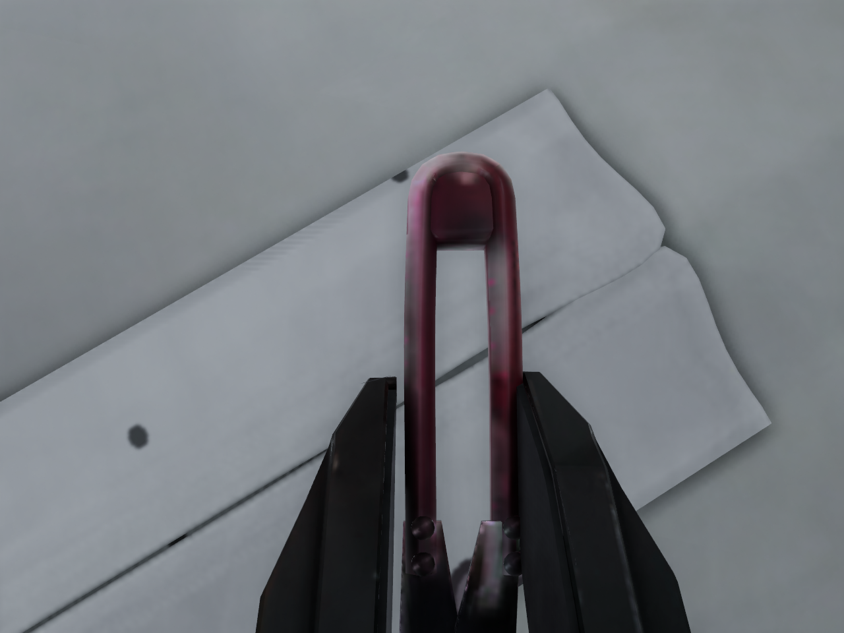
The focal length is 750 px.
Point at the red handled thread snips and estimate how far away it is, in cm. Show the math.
Pixel: (438, 197)
Edge pixels: (404, 391), (516, 393)
Span in the image = sqrt((516 - 404)^2 + (393 - 391)^2) = 112 px
Physical span ≈ 1.8 cm
Distance = focal length * physical span / span in the image = 750 * 1.8 / 112 = 12.1 cm
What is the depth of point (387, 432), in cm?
11.2
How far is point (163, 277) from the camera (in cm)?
18.7
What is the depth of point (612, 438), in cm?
17.7
